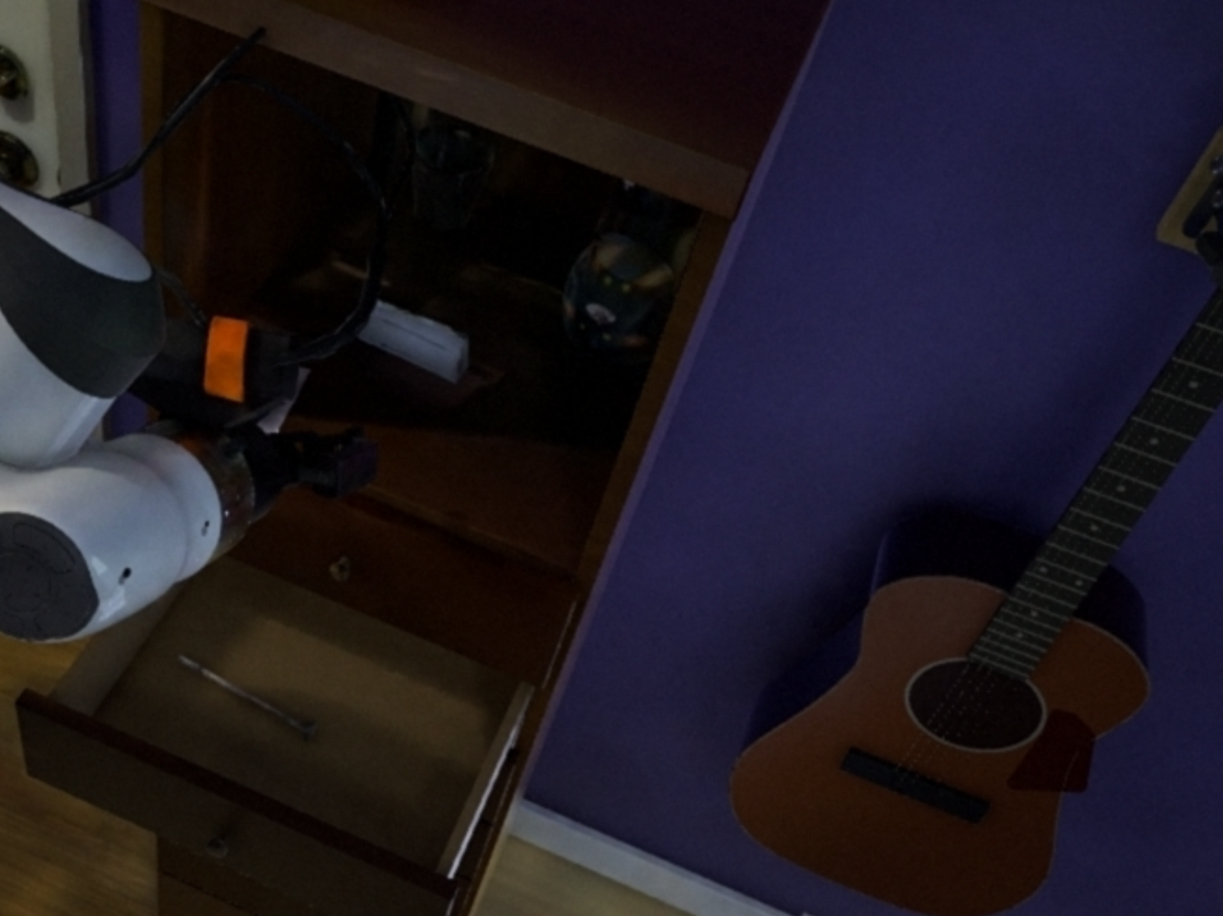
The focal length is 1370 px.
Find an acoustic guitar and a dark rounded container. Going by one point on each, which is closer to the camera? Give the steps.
Acoustic guitar: pixel (960, 726), depth ≈ 135.3 cm
Dark rounded container: pixel (629, 296), depth ≈ 109.2 cm
Depths: 109.2 < 135.3
Closer: dark rounded container
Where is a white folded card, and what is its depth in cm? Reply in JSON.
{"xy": [441, 352], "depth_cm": 110.5}
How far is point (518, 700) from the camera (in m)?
1.111
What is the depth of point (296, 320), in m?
1.132
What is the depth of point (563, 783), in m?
1.962
